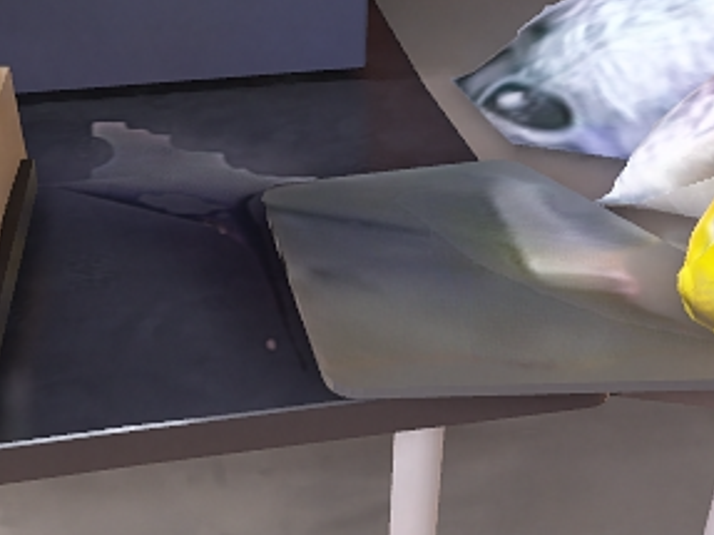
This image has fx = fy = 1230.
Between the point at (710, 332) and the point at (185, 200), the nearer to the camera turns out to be the point at (710, 332).
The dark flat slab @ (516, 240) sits 503 mm from the camera.
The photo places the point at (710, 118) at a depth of 517 mm.
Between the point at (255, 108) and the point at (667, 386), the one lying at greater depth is the point at (255, 108).
